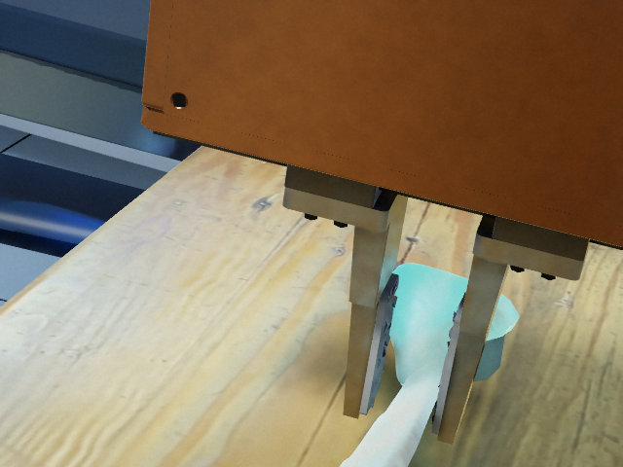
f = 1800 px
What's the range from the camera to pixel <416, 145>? 43.9 cm
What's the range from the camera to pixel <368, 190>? 45.2 cm
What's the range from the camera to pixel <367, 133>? 44.1 cm
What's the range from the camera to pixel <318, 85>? 43.9 cm
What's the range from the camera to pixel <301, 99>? 44.2 cm
